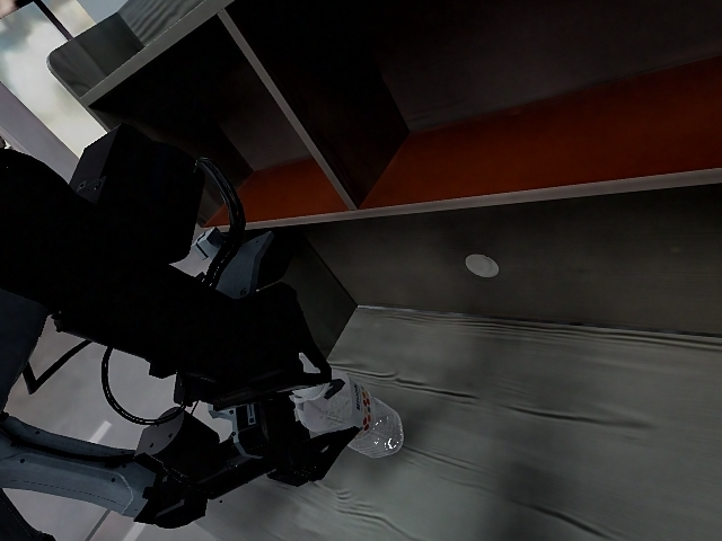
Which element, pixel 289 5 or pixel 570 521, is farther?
pixel 570 521

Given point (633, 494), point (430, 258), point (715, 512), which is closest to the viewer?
point (715, 512)

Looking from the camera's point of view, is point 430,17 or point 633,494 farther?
point 633,494

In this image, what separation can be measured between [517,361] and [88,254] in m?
0.57

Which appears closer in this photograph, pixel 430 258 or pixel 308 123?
pixel 308 123

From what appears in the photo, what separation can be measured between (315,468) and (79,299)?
35.9cm

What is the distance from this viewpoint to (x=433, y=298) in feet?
2.49

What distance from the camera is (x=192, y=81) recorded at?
2.066 feet

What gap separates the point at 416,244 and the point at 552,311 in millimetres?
214

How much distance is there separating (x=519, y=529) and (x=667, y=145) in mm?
414

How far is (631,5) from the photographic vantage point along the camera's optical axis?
1.087ft

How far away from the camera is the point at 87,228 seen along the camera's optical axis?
8.17 inches

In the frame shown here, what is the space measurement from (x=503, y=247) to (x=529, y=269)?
48 mm

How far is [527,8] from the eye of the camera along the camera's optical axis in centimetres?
36.5

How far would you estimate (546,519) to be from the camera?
48.4 cm

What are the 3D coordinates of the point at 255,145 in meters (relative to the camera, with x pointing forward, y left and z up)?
(0.673, 0.158, 0.186)

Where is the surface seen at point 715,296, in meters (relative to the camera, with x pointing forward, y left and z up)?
(0.490, -0.386, -0.029)

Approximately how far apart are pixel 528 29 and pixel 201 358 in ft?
1.19

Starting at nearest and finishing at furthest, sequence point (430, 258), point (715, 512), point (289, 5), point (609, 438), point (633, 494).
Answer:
point (289, 5) < point (715, 512) < point (633, 494) < point (609, 438) < point (430, 258)

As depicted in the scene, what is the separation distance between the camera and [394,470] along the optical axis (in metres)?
0.61

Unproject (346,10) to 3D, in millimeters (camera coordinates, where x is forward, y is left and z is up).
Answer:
(438, 14, 253)

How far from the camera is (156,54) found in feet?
1.35

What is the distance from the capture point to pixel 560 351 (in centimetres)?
61.4
